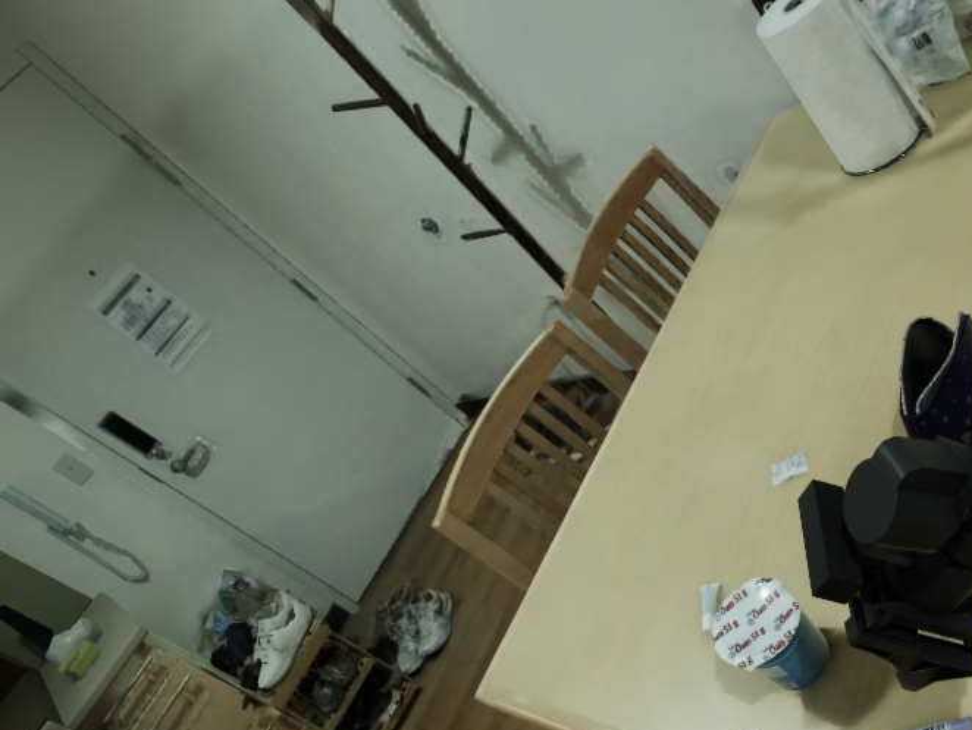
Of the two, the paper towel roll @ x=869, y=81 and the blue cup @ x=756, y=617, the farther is the paper towel roll.
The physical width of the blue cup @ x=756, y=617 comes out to 115 mm.
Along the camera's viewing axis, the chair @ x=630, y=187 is 1723 mm out.
